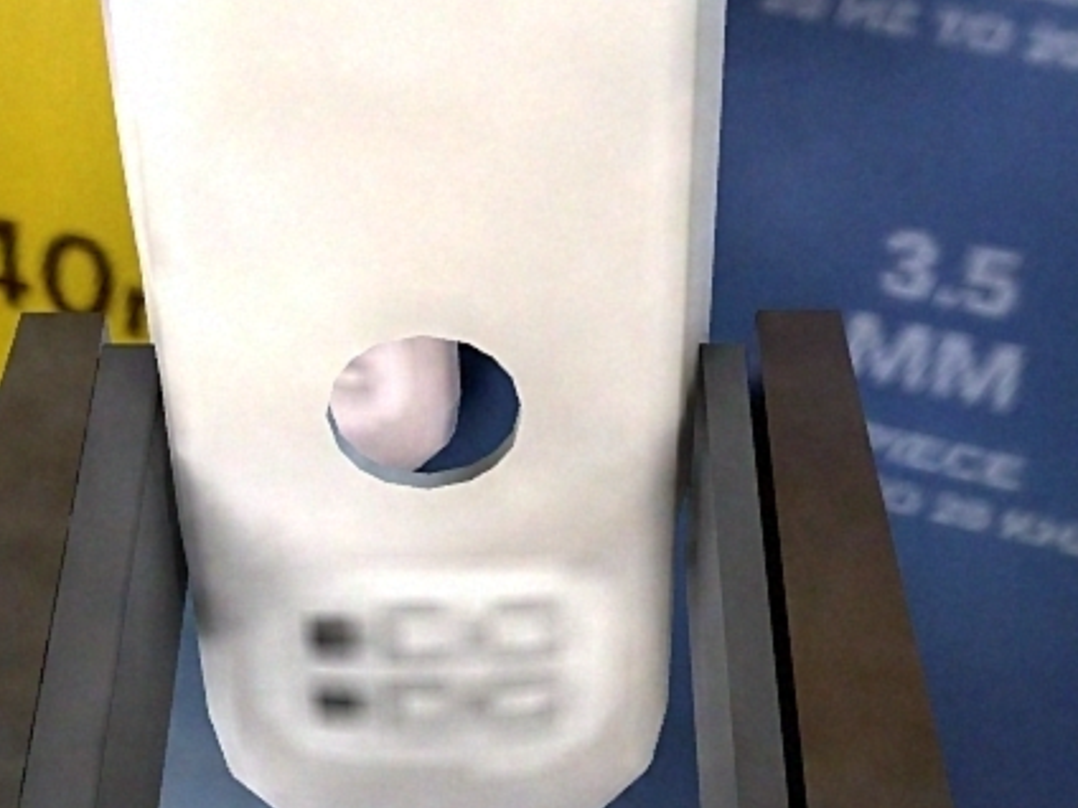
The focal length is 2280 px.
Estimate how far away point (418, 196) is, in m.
0.10
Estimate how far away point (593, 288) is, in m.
0.10
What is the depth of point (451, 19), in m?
0.09
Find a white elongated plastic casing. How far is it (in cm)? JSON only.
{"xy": [535, 120], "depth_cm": 9.6}
